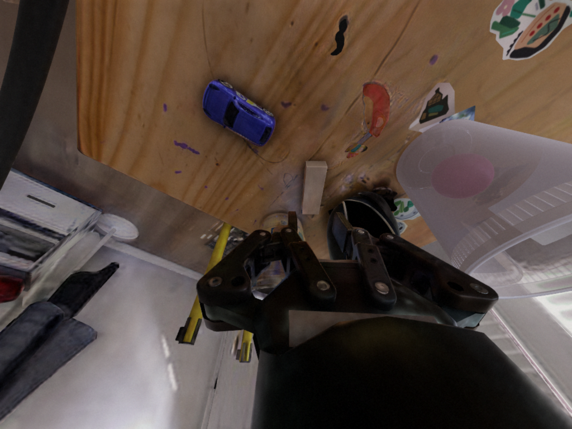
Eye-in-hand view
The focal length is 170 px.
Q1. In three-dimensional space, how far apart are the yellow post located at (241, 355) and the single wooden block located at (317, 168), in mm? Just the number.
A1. 1345

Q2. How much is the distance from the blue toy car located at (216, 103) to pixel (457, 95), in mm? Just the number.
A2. 225

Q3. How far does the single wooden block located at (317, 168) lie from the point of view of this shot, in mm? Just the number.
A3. 200

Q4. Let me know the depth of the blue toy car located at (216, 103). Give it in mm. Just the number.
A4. 154

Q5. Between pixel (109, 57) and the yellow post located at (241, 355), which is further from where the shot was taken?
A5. yellow post located at (241, 355)

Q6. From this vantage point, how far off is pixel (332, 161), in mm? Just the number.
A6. 210

